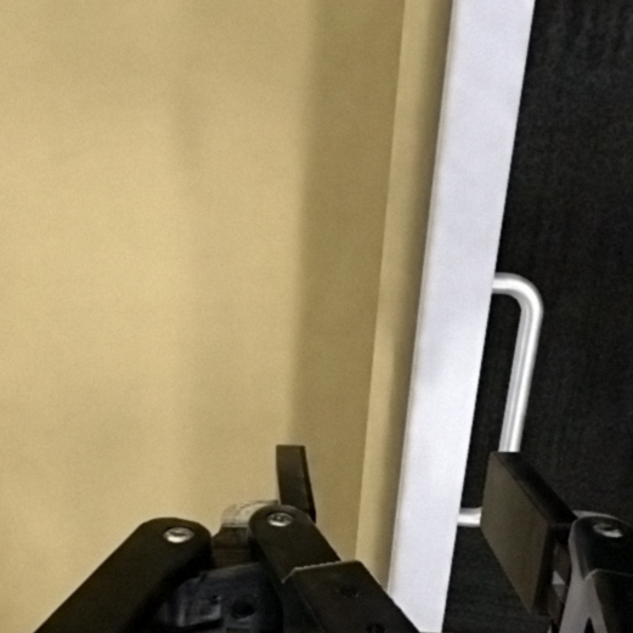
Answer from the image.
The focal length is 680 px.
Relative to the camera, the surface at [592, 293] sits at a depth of 0.879 m.
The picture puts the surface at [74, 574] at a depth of 0.370 m.
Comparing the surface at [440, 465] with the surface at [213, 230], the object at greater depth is the surface at [213, 230].
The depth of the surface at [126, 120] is 0.319 m.
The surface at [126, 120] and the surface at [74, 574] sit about 0.251 m from each other.
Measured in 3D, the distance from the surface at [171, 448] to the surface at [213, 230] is 0.116 m.
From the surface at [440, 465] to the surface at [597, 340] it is 0.740 m.
